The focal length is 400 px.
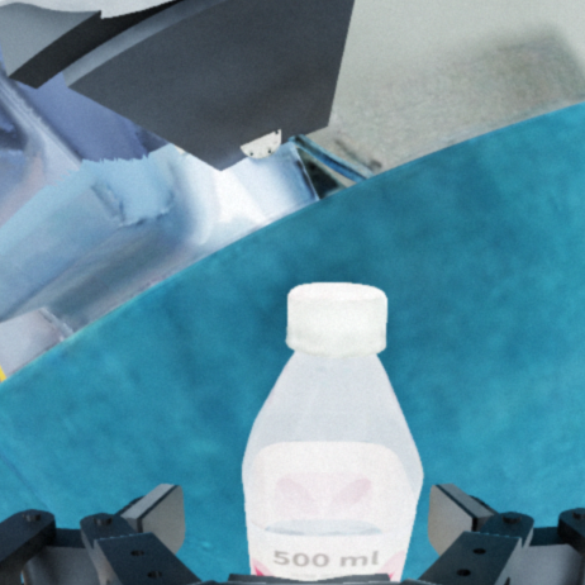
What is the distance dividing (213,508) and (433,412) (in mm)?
114

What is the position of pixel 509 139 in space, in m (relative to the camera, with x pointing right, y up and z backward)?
(0.087, 0.064, -0.140)

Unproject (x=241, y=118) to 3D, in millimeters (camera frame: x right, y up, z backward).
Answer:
(-42, 142, -306)

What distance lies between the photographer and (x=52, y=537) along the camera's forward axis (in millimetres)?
72

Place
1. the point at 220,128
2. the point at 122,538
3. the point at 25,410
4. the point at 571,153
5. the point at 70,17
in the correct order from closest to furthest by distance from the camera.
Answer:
the point at 122,538 → the point at 70,17 → the point at 571,153 → the point at 25,410 → the point at 220,128

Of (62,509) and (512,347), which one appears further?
(62,509)

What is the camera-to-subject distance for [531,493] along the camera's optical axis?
0.166 m

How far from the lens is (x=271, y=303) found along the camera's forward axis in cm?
15.5

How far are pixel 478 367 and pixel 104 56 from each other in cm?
21.0

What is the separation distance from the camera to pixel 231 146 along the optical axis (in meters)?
0.378

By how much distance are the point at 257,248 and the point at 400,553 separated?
0.121 metres

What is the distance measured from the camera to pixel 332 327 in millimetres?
109

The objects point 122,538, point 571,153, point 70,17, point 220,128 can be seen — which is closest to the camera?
point 122,538

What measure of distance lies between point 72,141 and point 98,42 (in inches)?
7.54

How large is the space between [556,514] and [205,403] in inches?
7.98

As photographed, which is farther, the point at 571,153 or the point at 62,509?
the point at 62,509

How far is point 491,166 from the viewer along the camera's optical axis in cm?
14.3

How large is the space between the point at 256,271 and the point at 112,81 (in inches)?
4.66

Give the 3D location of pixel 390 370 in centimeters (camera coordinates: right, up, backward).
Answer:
(4.0, -3.1, -15.8)

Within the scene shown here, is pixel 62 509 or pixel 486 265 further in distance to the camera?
pixel 62 509

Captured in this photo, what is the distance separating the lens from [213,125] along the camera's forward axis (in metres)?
0.296

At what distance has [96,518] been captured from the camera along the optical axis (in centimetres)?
7.8

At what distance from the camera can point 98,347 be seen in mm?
161
